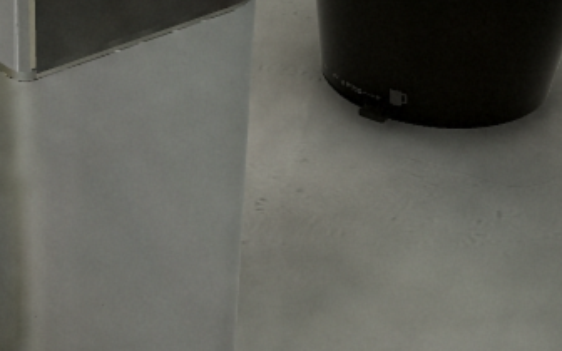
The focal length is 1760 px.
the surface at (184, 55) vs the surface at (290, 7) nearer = The surface at (184, 55).
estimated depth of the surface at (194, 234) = 47.9 centimetres.
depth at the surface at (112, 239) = 45.6 centimetres.
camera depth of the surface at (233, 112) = 46.8 centimetres.
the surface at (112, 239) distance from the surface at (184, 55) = 5.2 centimetres.
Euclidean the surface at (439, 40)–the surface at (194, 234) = 30.6 centimetres.
